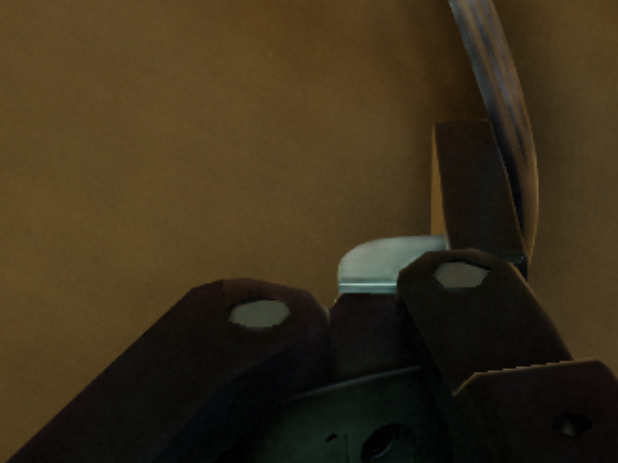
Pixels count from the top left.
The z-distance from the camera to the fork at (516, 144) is 160 mm.
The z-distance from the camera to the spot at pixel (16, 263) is 190 mm.
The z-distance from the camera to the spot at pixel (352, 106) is 178 mm.
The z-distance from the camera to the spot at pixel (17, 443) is 204 mm.
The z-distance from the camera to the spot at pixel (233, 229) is 187 mm.
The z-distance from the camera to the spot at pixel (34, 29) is 175 mm.
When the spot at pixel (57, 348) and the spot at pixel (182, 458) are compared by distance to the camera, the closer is the spot at pixel (182, 458).
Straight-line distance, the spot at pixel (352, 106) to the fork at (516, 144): 27 mm.
